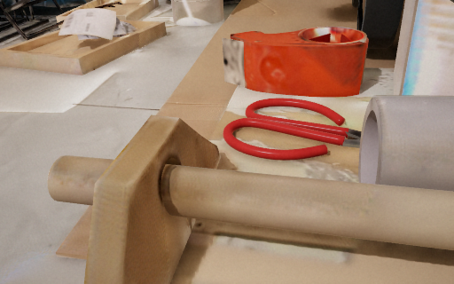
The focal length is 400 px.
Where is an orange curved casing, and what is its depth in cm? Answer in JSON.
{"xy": [333, 51], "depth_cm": 41.8}
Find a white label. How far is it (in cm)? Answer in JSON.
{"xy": [97, 22], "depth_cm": 71.1}
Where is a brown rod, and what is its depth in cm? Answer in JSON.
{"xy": [367, 216], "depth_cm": 19.9}
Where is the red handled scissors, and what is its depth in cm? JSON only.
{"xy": [259, 122], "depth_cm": 38.1}
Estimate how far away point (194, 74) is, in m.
0.58
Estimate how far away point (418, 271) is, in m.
0.23
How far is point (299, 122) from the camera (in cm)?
37.4
